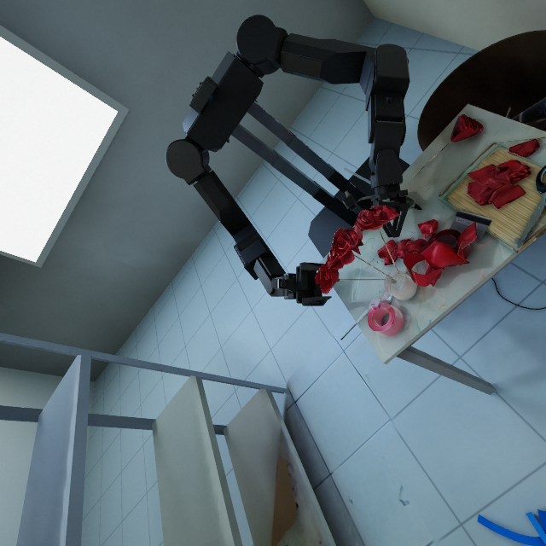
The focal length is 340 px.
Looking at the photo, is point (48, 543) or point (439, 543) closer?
point (48, 543)

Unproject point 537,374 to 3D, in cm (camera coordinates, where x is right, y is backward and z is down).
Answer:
(90.6, -117.3, 34.6)

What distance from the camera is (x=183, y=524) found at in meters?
1.28

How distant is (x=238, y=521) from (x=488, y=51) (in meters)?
2.53

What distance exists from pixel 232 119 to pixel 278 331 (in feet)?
4.74

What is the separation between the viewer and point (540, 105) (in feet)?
3.84

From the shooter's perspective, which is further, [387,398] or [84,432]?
[387,398]

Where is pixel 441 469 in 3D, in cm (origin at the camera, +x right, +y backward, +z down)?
(62.9, -128.0, 73.4)

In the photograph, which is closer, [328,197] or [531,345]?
[531,345]

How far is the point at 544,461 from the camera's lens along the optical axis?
108.3 cm

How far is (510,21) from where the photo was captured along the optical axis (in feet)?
4.75

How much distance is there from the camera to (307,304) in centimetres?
89.4

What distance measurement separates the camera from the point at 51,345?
4.000ft

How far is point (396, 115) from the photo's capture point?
787 mm

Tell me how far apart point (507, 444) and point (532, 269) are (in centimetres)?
64.0

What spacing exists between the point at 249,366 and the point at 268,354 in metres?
0.19

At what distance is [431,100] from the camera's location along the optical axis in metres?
1.47
